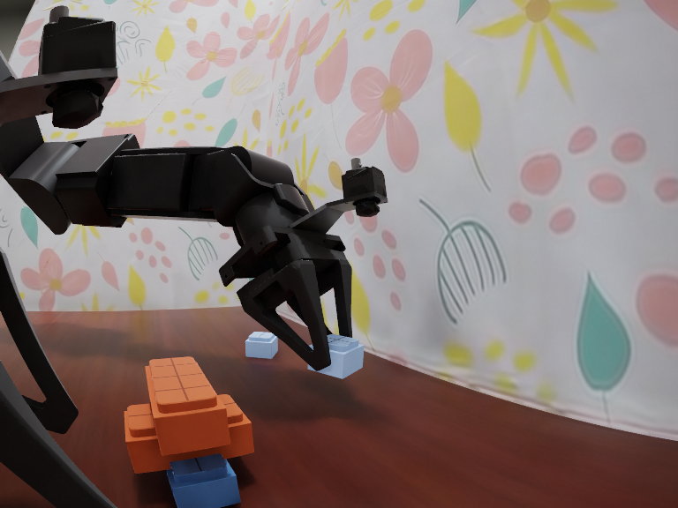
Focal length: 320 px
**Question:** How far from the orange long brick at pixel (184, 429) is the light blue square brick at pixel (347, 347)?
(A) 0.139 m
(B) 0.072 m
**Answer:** (A)

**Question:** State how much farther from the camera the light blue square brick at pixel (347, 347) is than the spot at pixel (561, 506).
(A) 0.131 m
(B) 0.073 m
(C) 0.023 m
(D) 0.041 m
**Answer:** (A)

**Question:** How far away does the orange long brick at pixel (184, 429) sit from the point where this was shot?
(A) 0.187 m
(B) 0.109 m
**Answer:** (B)

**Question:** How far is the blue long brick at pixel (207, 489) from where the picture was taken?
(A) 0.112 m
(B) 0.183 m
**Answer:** (A)

